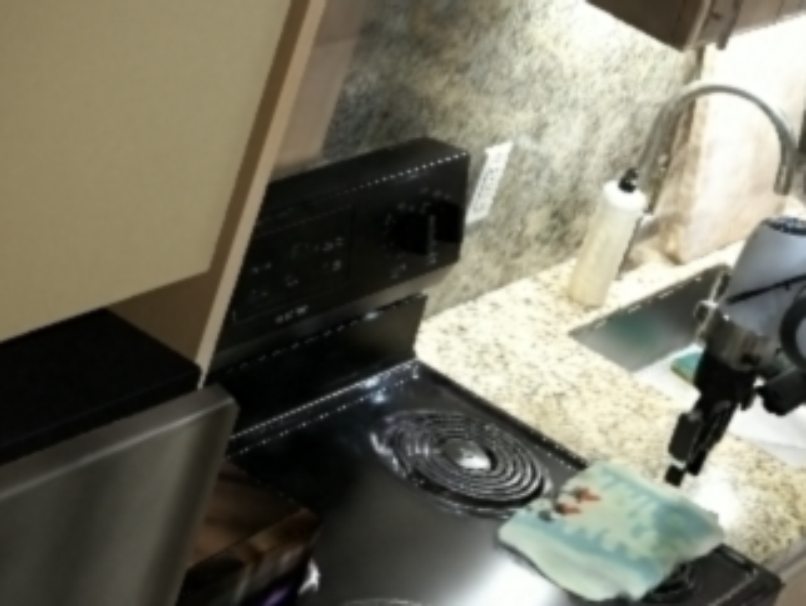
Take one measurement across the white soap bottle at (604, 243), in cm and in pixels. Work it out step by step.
Real size ≈ 17.7 cm
Endpoints: (582, 302), (624, 193)
Size in the image = sqrt((624 - 582)^2 + (302 - 193)^2) = 117 px
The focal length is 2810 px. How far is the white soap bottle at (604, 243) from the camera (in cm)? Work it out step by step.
Distance from the camera = focal length * real size / size in the image = 2810 * 17.7 / 117 = 425.1 cm
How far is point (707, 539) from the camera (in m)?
3.42
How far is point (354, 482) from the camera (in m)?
3.28
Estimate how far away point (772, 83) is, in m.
4.39
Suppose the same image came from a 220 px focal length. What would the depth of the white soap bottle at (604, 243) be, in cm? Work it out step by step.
Distance from the camera = focal length * real size / size in the image = 220 * 17.7 / 117 = 33.3 cm
